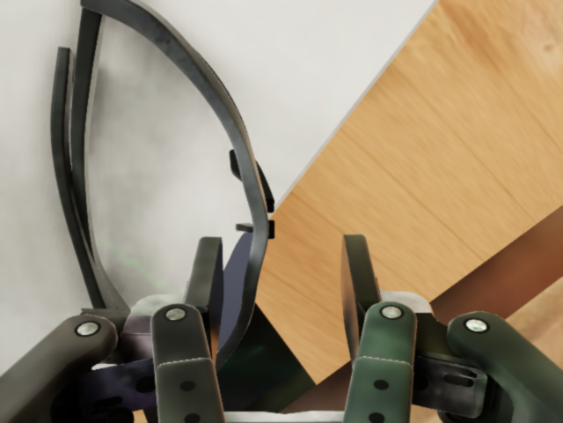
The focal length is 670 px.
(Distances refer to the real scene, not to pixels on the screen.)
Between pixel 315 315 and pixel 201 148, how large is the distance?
107.5 centimetres

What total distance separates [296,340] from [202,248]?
1122mm

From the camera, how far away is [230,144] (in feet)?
0.762

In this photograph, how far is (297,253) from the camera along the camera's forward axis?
119.6 centimetres

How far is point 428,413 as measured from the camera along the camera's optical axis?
0.330m

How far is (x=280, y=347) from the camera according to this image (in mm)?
424

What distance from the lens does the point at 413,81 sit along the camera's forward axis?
114.7 cm

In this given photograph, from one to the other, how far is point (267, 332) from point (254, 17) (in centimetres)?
26.2

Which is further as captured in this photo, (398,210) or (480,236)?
(480,236)

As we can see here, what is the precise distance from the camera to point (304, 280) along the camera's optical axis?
1230 mm

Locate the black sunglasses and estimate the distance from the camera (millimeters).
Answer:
[253, 183], 190 millimeters

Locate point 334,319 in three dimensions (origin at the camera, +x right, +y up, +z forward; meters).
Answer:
(0.103, -0.208, 1.304)

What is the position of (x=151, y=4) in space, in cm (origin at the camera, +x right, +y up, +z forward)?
(-3.9, 6.2, 20.1)

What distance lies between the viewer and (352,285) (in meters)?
0.171

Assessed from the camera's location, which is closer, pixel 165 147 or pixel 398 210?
pixel 165 147

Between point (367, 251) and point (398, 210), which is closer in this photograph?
point (367, 251)

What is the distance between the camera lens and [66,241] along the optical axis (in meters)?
0.220

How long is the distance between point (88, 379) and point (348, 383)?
241 millimetres
